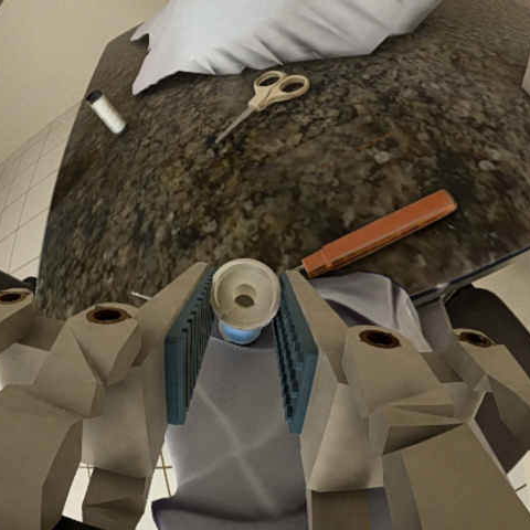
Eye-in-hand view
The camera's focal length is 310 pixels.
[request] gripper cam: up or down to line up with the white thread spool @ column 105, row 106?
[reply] Up, as the camera sees it.
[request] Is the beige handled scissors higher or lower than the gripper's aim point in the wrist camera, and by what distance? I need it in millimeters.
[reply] Shift 128 mm up to line up.
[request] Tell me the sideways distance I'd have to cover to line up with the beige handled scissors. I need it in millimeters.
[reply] From here, 11 mm right.
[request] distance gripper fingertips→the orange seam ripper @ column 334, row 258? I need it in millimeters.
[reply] The gap is 83 mm.
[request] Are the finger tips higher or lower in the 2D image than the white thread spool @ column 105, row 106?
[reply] In the 2D image, the finger tips appear lower than the white thread spool @ column 105, row 106.
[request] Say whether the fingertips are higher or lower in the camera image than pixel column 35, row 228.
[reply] In the camera image, the fingertips appear lower than pixel column 35, row 228.
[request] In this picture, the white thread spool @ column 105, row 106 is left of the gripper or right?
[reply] Confirmed: left.
